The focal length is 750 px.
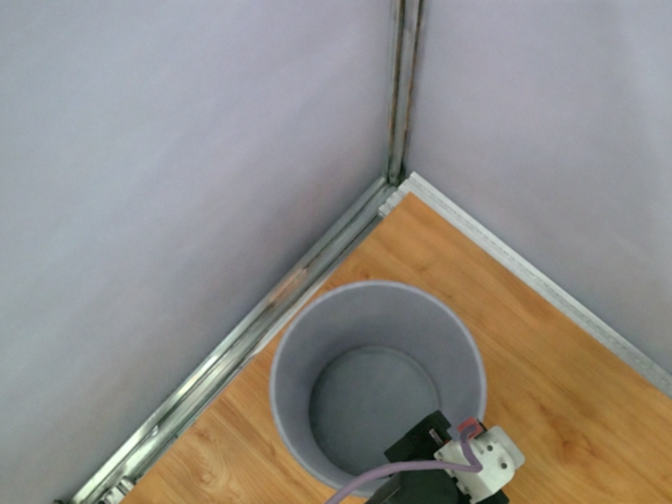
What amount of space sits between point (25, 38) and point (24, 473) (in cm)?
65.2

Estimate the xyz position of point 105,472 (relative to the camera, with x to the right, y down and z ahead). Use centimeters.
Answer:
(-34.9, 33.4, 113.5)

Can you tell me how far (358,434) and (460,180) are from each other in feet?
1.35

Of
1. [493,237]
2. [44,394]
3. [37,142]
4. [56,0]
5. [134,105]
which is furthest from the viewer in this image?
[493,237]

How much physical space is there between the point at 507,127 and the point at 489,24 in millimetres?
167

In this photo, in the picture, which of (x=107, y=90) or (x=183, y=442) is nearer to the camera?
(x=107, y=90)

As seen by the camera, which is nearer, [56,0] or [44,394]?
[56,0]

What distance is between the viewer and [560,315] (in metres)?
1.14

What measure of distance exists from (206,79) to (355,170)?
53.5 cm

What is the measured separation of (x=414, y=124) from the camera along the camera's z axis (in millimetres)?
1112

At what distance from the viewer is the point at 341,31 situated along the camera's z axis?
2.600ft

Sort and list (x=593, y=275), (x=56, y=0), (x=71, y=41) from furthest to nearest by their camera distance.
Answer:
1. (x=593, y=275)
2. (x=71, y=41)
3. (x=56, y=0)

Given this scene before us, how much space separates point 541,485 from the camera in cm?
106.7

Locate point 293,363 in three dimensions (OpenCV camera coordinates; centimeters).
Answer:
(-5.4, 14.0, 94.0)

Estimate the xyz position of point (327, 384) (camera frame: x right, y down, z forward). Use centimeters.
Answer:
(-1.3, 19.7, 111.9)

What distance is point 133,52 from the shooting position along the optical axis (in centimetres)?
54.5

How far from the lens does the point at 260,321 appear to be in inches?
47.23

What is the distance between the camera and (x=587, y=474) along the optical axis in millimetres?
1069

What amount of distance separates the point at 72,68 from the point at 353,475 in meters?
0.75

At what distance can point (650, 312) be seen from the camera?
1027 millimetres

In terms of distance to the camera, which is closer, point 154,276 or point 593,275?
point 154,276

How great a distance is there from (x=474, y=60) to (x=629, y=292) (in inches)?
15.76

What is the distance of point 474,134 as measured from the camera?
1.00 m
